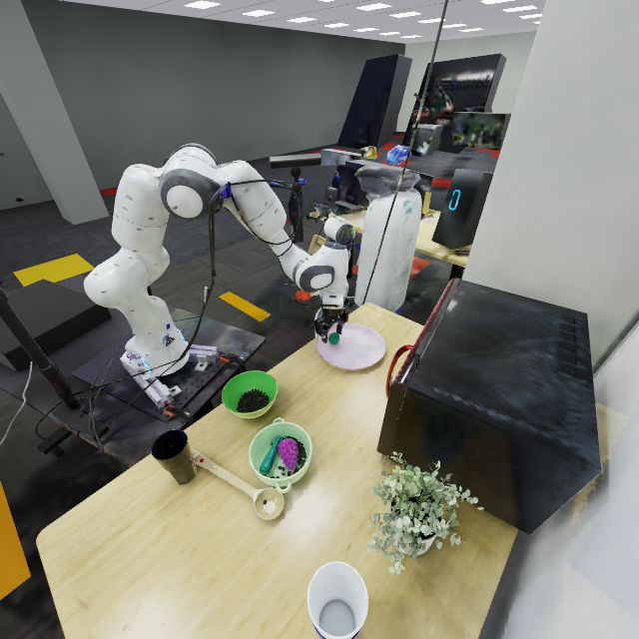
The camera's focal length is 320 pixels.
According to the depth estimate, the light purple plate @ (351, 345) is 115.6 centimeters from the camera.
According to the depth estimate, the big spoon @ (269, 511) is 71.0 centimeters from the camera.
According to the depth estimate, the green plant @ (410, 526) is 54.5 centimeters from the camera.
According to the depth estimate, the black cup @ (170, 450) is 75.7 centimeters from the camera.
